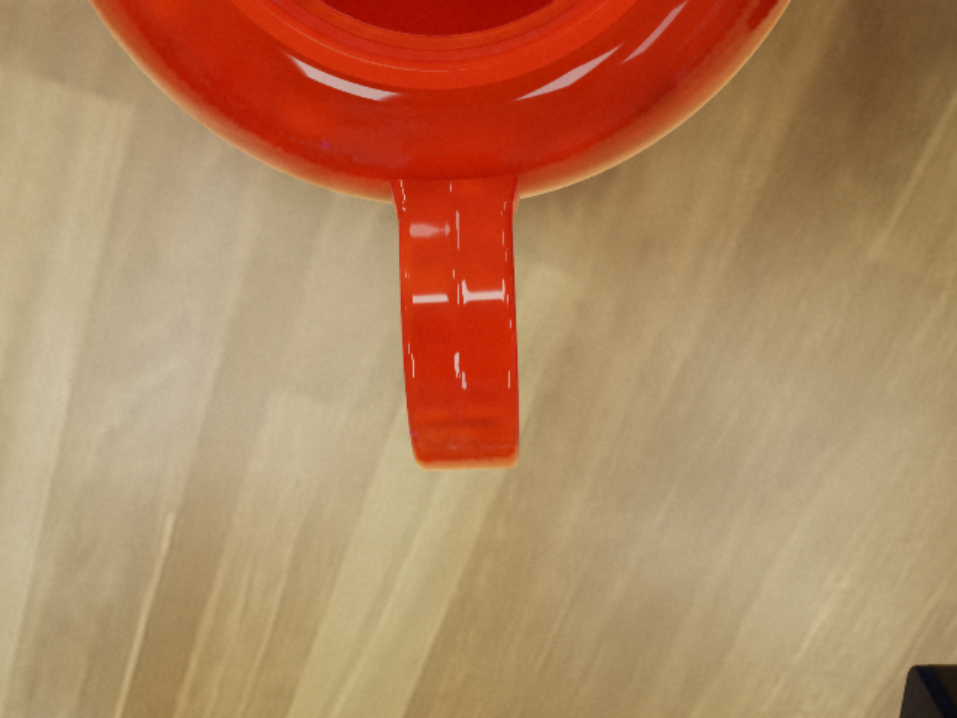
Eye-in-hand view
Is the spot at column 220, row 620 beyond where the jaws end up after a 9cm advance along their pointing direction? Reply YES or NO.
YES

To get my fingers lined up with the spot at column 912, row 651, which way and how far do I move sideways?
right 10.9cm

Is the spot at column 220, row 620 right of the gripper or left of it?
left

